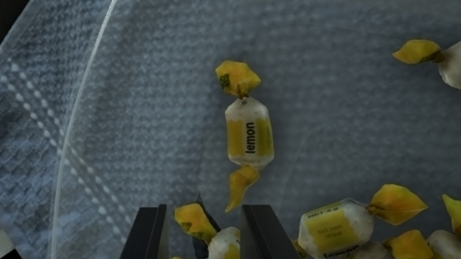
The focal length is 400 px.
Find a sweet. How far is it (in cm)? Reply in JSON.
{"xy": [247, 132], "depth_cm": 13.5}
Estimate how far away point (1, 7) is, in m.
0.189
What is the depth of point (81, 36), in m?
0.164
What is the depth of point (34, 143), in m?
0.188
